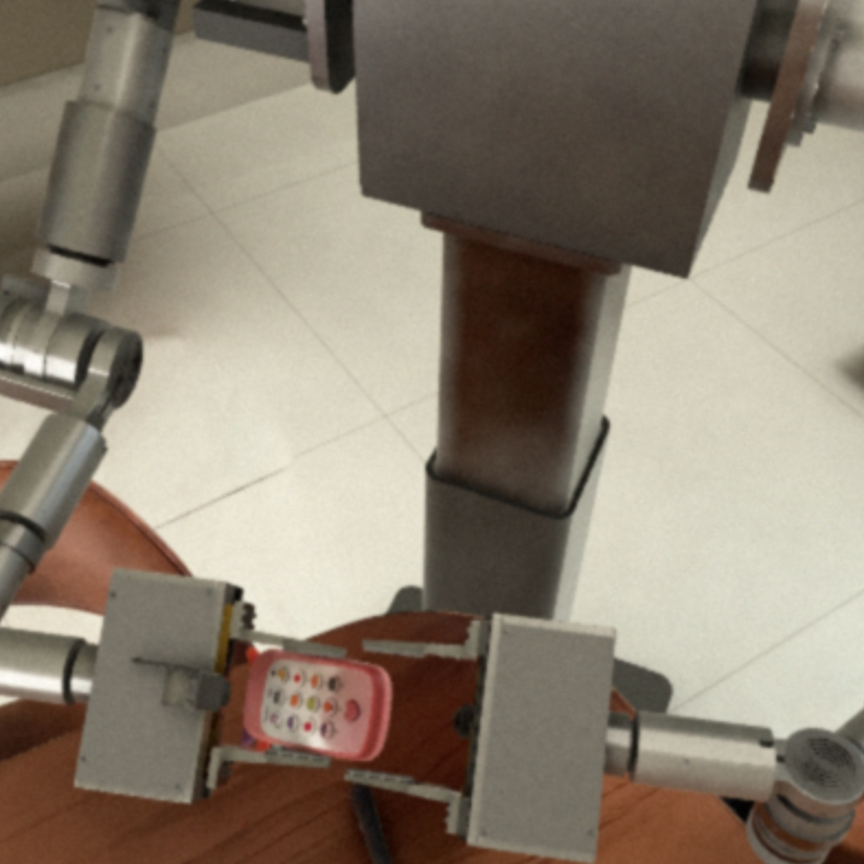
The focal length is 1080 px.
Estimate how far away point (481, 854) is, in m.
0.864
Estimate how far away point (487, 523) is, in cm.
112.6
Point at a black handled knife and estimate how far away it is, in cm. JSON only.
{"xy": [367, 819], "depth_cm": 87.4}
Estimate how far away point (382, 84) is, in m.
0.800
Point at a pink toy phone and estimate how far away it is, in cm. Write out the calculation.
Pixel: (305, 709)
Edges: (310, 751), (321, 655)
Size in the image = √((321 − 310)² + (751 − 655)²) = 97 px
Real size ≈ 6.6 cm
Depth = focal length × real size / size in the image = 1080 × 6.6 / 97 = 73.5 cm
